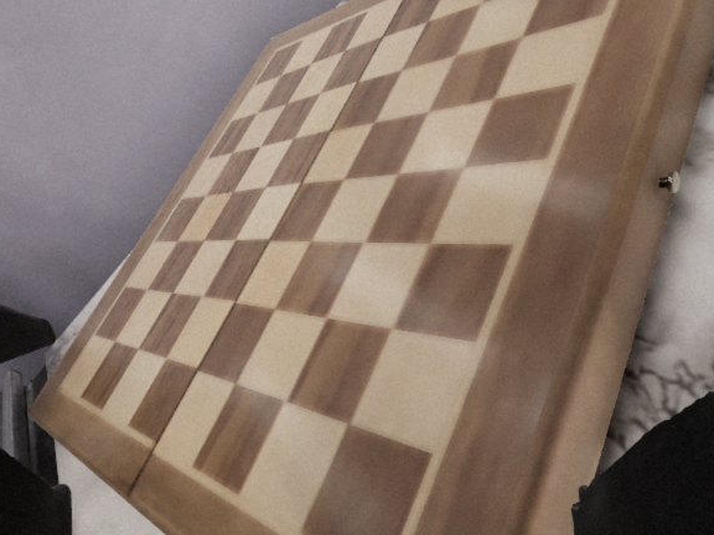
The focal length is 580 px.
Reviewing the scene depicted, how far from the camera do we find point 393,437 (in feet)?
0.496

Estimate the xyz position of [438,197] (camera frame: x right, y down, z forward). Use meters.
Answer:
(0.027, -0.023, 0.194)

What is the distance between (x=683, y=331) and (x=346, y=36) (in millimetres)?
244

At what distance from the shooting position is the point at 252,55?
1.549 feet

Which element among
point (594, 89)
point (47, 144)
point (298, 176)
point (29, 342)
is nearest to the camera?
point (594, 89)

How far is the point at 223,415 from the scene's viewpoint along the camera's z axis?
0.201m

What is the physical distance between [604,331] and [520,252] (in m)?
0.031

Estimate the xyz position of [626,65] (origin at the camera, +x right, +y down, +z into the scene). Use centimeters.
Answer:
(8.0, -6.0, 17.4)

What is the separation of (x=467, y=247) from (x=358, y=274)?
0.136ft

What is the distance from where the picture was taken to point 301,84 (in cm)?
32.4

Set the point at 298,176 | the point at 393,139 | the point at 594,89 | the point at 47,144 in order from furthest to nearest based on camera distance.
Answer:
the point at 47,144
the point at 298,176
the point at 393,139
the point at 594,89

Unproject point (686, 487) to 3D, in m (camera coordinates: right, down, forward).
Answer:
(0.038, 0.025, 0.067)

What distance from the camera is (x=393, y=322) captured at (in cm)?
17.5

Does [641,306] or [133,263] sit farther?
[133,263]

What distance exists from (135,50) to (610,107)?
37.2 centimetres

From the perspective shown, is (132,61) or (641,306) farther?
(132,61)

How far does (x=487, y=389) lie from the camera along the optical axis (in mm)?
142

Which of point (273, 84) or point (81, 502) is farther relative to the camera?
point (273, 84)

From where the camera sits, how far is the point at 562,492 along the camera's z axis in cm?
12.9

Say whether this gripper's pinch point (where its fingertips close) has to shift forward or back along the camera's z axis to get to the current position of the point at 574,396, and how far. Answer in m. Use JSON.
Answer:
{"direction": "forward", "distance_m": 0.032}

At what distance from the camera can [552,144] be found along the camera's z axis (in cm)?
17.5

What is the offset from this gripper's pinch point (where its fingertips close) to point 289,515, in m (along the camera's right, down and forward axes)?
(-0.012, 0.031, 0.059)

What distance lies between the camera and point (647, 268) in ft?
0.517

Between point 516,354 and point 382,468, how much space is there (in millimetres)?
45

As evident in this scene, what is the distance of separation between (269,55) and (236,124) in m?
0.068

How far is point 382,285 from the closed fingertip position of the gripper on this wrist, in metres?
0.094

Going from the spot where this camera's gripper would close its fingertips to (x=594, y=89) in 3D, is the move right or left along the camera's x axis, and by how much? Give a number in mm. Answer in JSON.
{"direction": "right", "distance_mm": 79}
